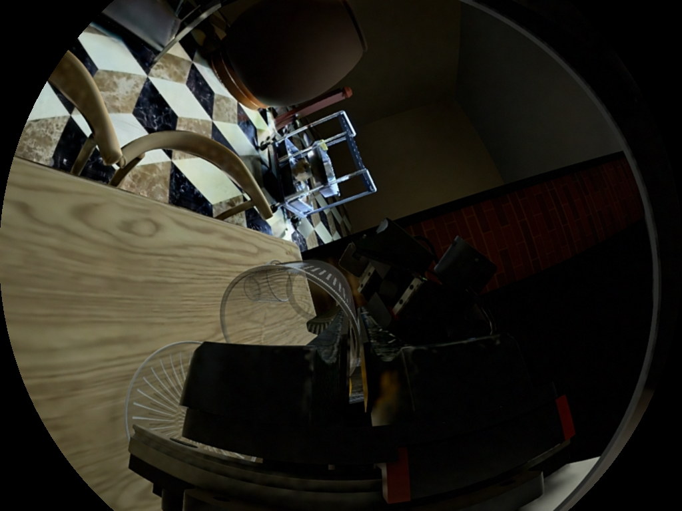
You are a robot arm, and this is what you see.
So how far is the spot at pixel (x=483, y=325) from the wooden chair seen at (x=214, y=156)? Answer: roughly 64 centimetres
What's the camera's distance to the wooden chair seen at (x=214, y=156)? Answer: roughly 48 centimetres
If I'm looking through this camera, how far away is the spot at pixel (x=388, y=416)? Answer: roughly 5 centimetres
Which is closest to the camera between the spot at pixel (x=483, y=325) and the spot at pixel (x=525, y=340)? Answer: the spot at pixel (x=483, y=325)
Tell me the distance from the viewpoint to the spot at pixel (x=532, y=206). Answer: roughly 107 centimetres
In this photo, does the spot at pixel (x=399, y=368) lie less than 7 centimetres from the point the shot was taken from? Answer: yes
